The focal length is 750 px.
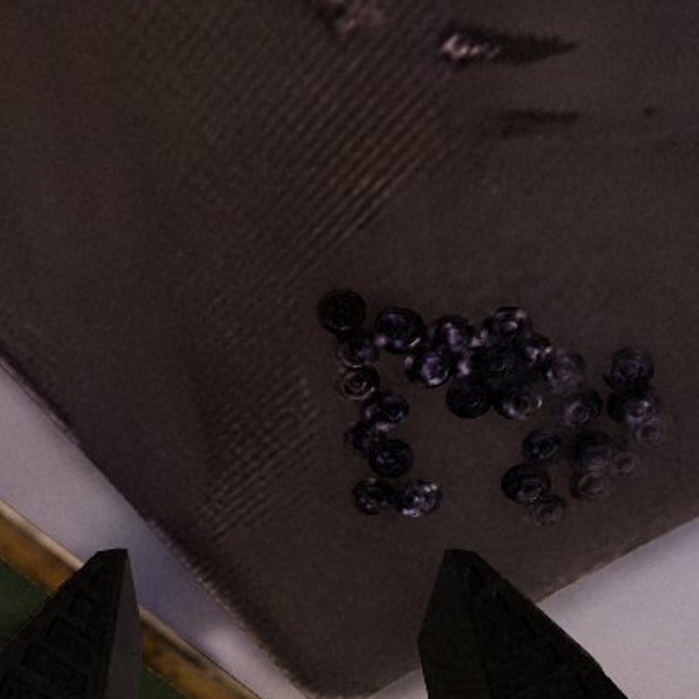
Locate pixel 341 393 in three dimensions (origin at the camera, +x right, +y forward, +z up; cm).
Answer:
(-0.2, 16.9, -1.0)

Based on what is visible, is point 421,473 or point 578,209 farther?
point 421,473

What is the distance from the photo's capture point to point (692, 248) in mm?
161

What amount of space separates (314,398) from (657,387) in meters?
0.07

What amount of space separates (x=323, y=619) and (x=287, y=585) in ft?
0.05

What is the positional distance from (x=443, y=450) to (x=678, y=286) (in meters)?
0.06

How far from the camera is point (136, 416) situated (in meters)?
0.17

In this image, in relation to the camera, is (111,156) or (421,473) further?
(421,473)

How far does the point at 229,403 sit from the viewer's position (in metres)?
0.17

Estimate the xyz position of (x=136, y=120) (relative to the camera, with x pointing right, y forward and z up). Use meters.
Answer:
(-0.042, 0.147, 0.045)

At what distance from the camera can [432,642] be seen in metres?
0.12

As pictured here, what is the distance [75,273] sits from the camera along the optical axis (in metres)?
0.16

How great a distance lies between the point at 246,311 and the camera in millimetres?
162

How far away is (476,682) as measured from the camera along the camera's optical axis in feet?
0.32

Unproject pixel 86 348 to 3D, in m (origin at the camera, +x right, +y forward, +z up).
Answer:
(-0.060, 0.164, 0.000)

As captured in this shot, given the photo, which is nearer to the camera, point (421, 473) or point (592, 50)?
point (592, 50)

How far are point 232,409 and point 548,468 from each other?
0.242ft

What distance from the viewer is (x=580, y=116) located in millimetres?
151

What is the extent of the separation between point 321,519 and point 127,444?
51 mm

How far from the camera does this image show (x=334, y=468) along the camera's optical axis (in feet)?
0.58

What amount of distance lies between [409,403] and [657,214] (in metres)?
0.06
